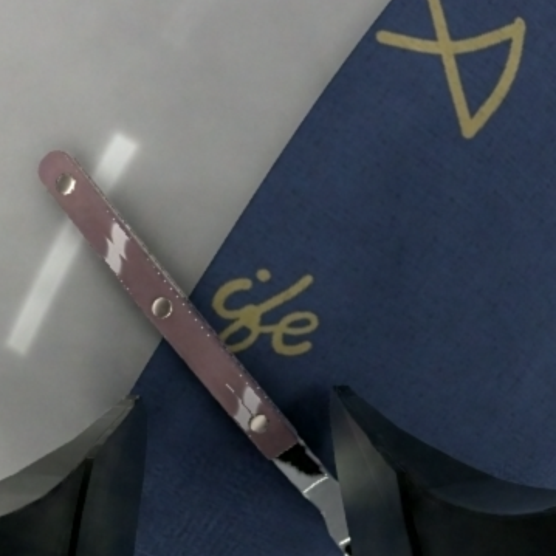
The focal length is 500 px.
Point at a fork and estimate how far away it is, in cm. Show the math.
Pixel: (191, 333)
Endpoints: (189, 366), (221, 340)
Span in the image = sqrt((221 - 189)**2 + (366 - 340)**2) = 41 px
Physical span ~ 1.2 cm
Distance from the camera = focal length * physical span / span in the image = 500 * 1.2 / 41 = 14.6 cm
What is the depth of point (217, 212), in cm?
14.6
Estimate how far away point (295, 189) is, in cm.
14.3
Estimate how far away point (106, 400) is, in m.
0.16
